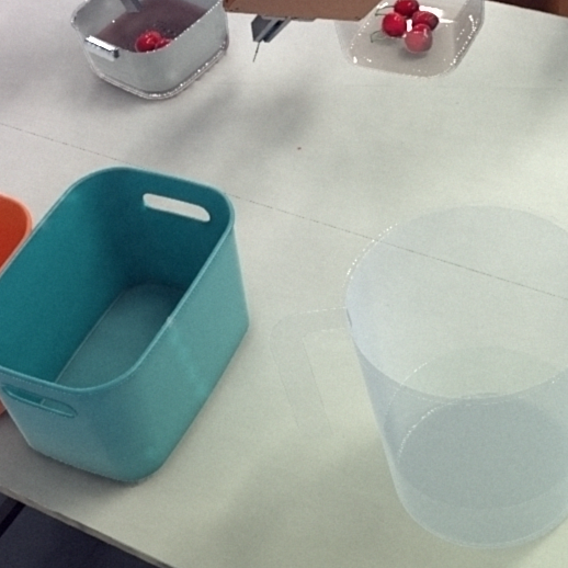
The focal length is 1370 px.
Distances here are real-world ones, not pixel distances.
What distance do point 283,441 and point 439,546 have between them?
17.6cm

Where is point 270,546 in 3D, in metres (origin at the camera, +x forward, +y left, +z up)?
(1.153, 0.012, -0.220)

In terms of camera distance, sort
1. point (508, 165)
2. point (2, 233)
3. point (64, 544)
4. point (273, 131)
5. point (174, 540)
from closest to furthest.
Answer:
point (174, 540) < point (2, 233) < point (508, 165) < point (273, 131) < point (64, 544)

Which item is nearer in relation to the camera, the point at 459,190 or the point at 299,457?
the point at 299,457

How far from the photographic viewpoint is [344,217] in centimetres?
139.9

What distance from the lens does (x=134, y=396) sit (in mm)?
1133

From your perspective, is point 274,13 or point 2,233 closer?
point 2,233

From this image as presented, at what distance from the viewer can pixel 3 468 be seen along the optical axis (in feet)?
4.11

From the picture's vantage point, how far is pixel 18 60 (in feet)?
5.48

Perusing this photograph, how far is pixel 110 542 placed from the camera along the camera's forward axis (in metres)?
1.20

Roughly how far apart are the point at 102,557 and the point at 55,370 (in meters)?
0.86

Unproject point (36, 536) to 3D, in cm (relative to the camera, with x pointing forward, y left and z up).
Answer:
(214.3, 38.6, -39.5)

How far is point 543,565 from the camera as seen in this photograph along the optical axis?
1102 millimetres

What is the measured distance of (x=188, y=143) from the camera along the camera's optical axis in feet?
4.97

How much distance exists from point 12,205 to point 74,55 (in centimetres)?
43.5

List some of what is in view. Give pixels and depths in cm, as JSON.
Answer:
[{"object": "translucent basin", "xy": [201, 47], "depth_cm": 156.2}, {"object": "teal basket", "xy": [103, 377], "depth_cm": 130.5}, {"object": "clear tall container", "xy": [458, 384], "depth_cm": 115.8}]

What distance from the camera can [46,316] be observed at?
1.28m

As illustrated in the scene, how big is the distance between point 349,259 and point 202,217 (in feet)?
0.57
